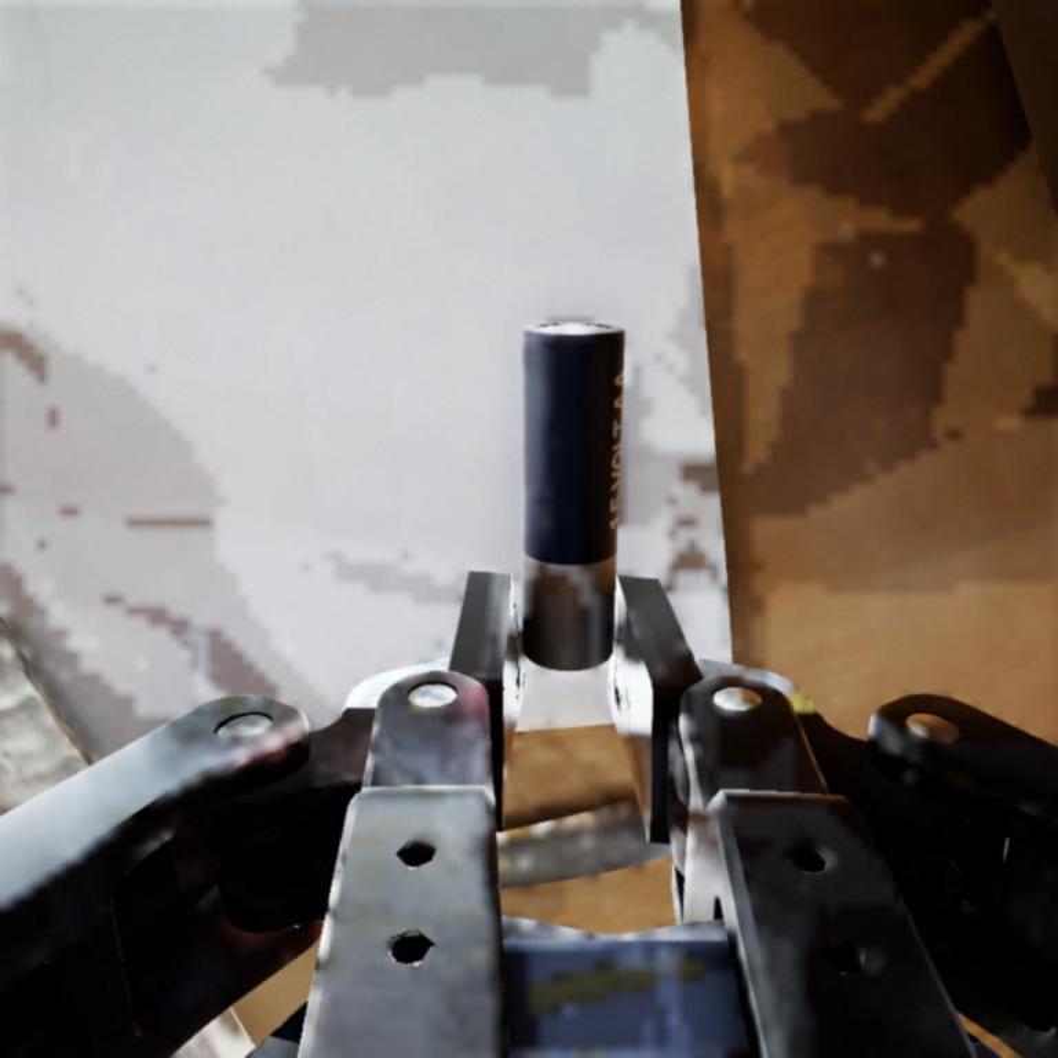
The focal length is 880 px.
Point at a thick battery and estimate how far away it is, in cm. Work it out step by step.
Pixel: (564, 605)
Opposite edges: (573, 322), (573, 670)
Size in the image = 670 - 322 = 348 px
True size: about 5.0 cm
Distance from the camera = focal length * true size / size in the image = 880 * 5.0 / 348 = 12.6 cm
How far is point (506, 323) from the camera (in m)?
0.150
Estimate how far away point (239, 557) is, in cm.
16.3
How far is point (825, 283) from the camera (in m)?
0.150
